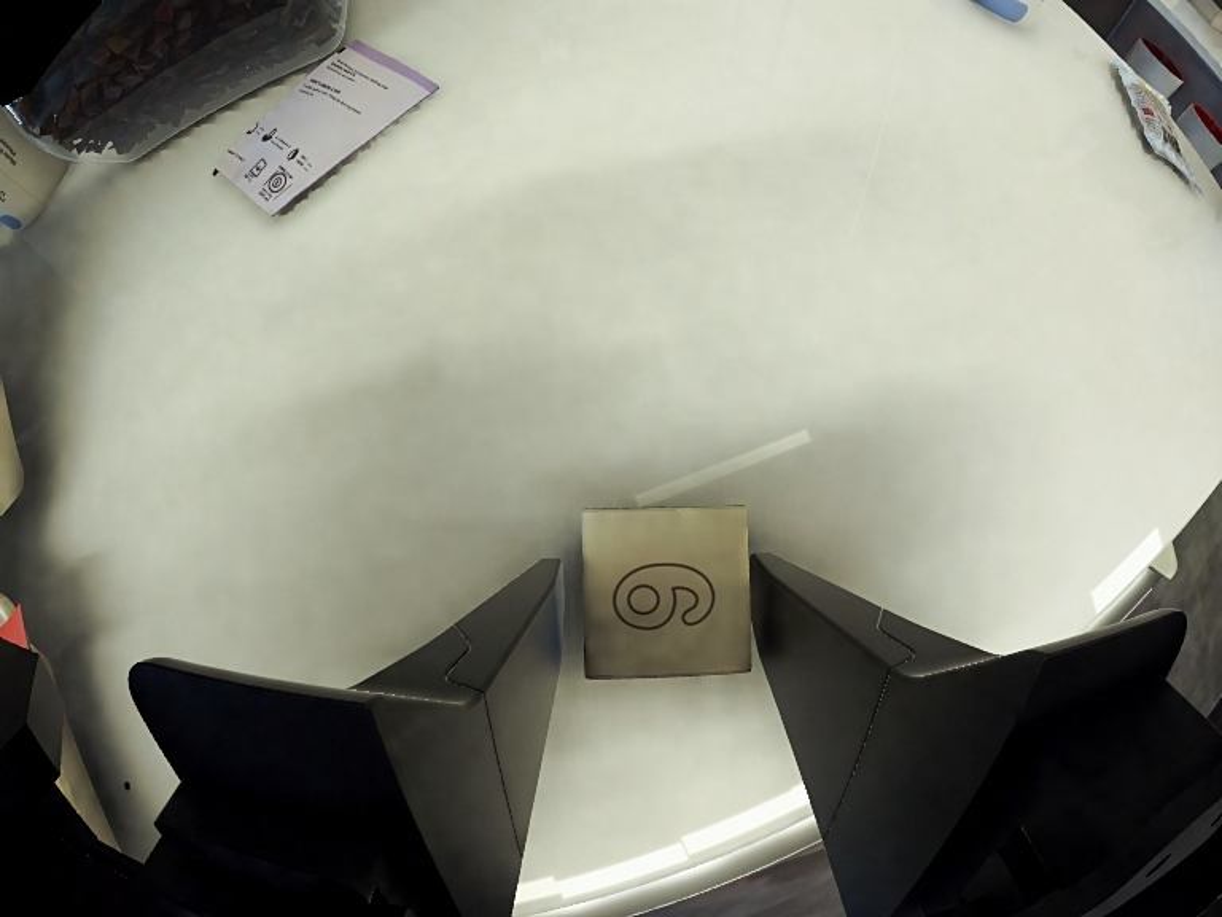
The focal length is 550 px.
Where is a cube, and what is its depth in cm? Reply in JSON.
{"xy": [672, 559], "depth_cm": 9.4}
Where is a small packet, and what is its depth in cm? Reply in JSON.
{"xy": [299, 158], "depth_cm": 15.0}
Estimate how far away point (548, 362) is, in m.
0.135
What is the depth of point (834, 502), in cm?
12.7
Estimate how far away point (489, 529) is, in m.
0.126
